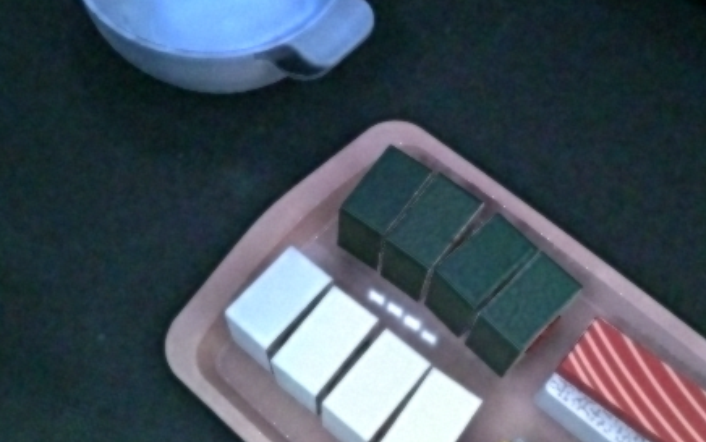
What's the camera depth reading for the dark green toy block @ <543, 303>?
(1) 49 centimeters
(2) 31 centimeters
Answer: (2) 31 centimeters
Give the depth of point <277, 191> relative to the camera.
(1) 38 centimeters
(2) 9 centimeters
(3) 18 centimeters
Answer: (1) 38 centimeters
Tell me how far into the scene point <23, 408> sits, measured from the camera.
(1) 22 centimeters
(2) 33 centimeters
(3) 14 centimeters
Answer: (2) 33 centimeters
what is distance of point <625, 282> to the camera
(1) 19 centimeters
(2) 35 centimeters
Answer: (2) 35 centimeters
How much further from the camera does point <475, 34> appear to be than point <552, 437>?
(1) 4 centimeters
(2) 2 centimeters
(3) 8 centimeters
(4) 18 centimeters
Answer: (3) 8 centimeters
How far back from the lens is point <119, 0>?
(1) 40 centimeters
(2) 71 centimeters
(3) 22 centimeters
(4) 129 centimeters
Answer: (1) 40 centimeters
